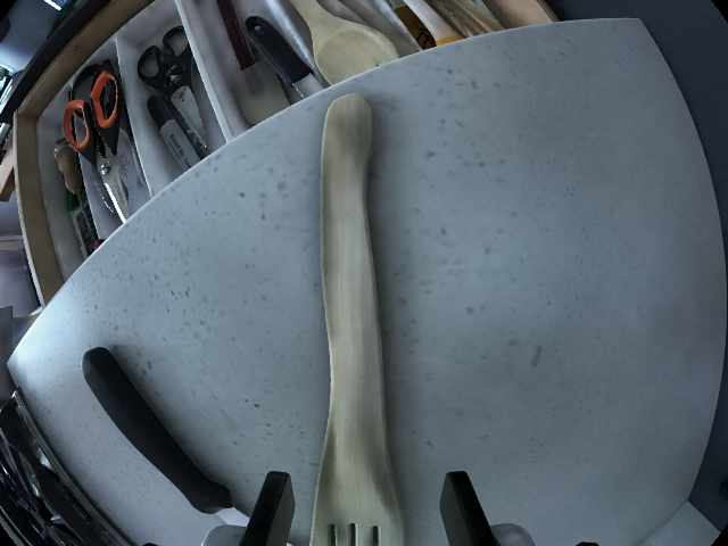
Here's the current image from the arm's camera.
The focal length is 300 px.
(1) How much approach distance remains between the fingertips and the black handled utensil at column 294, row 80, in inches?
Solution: approximately 6.2in
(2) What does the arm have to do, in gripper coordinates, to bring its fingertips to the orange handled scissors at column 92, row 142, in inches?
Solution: left by 11.4in, up by 7.8in, forward by 5.7in
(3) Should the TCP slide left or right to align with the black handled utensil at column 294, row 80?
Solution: left
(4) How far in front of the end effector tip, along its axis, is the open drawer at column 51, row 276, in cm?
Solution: approximately 14.4cm
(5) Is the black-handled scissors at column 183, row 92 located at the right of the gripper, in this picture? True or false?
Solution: false
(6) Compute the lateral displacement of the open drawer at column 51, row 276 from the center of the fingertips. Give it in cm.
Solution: left by 37.7cm
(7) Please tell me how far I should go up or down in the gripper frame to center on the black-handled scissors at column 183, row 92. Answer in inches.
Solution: up by 9.8in
